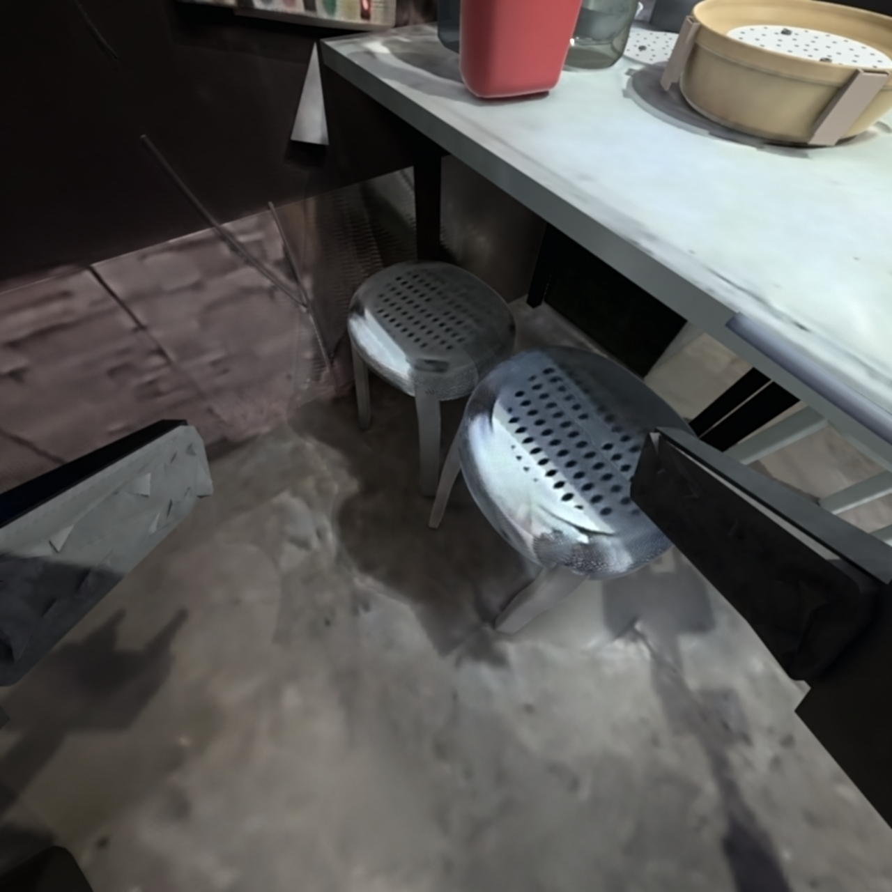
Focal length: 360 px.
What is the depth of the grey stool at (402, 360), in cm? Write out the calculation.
True size: about 24.2 cm
Endpoints: (347, 329), (466, 395)
Size in the image = sqrt((466 - 347)^2 + (395 - 329)^2) = 136 px
Depth = focal length * true size / size in the image = 360 * 24.2 / 136 = 64.1 cm
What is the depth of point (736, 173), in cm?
36.0
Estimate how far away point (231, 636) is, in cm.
76.7
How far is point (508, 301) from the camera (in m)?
1.30
